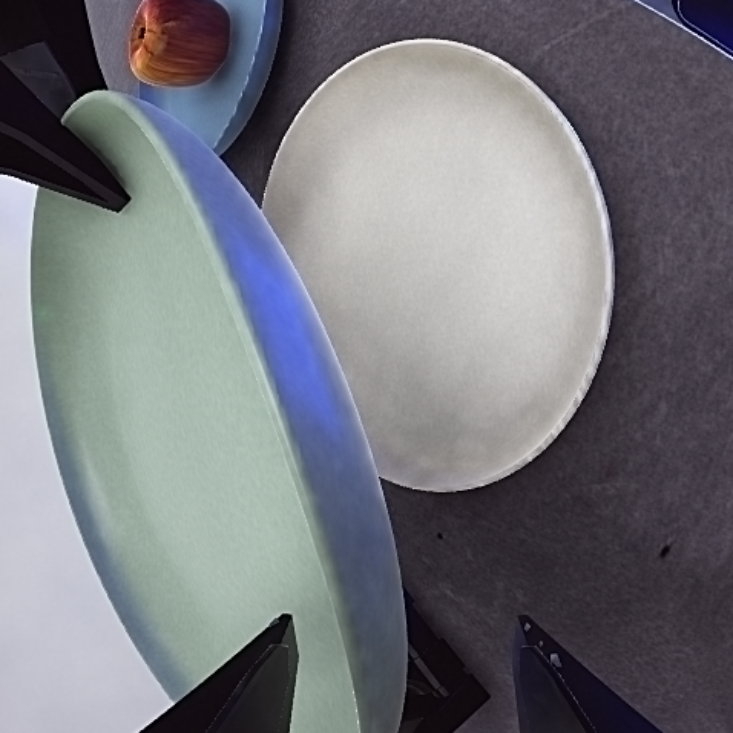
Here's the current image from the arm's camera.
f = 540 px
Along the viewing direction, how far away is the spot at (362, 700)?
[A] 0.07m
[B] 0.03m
[A] 0.07m
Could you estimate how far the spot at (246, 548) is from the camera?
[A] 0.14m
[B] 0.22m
[A] 0.14m
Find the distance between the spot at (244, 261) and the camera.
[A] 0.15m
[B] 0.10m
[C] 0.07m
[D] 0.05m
[C] 0.07m
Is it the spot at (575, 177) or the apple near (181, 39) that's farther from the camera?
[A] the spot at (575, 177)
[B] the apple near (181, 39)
[B] the apple near (181, 39)
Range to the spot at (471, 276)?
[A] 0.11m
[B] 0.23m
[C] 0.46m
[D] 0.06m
[B] 0.23m
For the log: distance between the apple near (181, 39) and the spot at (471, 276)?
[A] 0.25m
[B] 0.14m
[A] 0.25m
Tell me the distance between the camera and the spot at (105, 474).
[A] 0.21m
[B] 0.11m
[A] 0.21m
